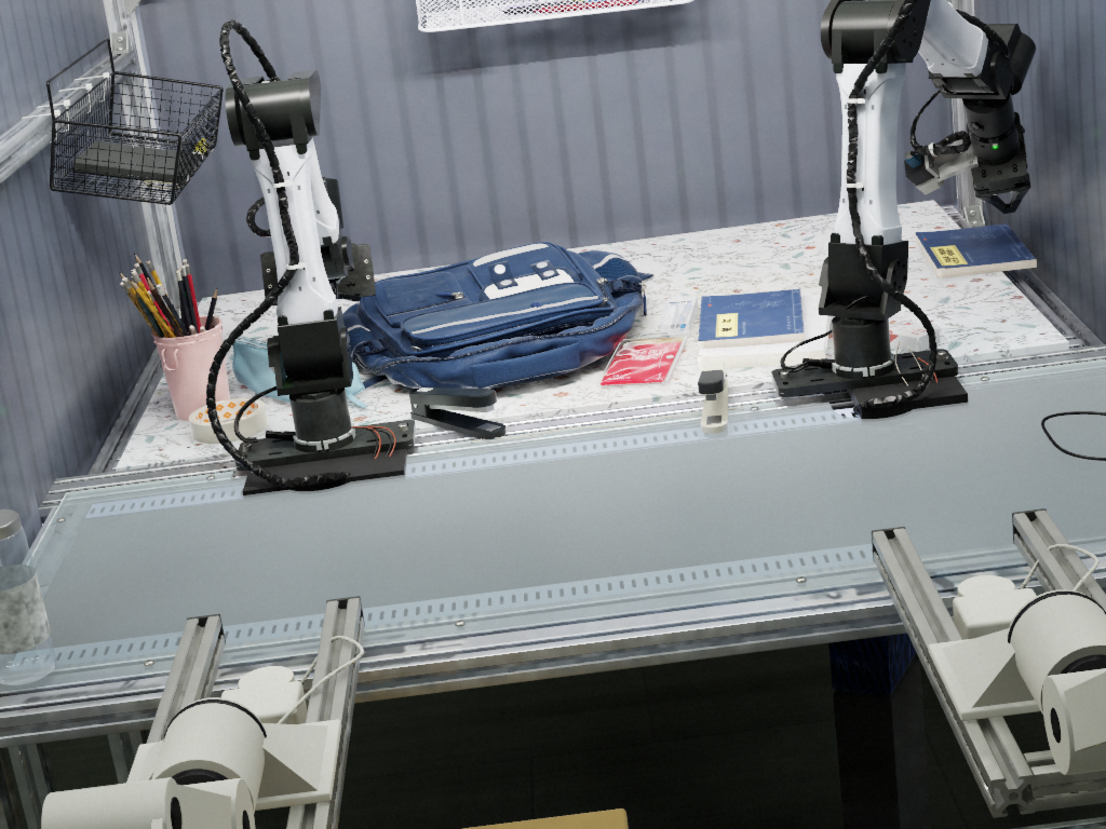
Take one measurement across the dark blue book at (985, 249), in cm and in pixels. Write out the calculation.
Actual size: about 13.0 cm
Edges: (924, 255), (1024, 246)
Apparent size = sqrt((1024 - 924)^2 + (255 - 246)^2) = 100 px
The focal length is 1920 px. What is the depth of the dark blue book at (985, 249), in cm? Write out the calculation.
Depth = focal length * actual size / apparent size = 1920 * 13.0 / 100 = 249.6 cm
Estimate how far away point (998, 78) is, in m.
2.243
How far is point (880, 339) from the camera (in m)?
2.099
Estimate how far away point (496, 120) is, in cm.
282.8
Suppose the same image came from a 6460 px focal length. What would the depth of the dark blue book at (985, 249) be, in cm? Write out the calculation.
Depth = focal length * actual size / apparent size = 6460 * 13.0 / 100 = 839.8 cm
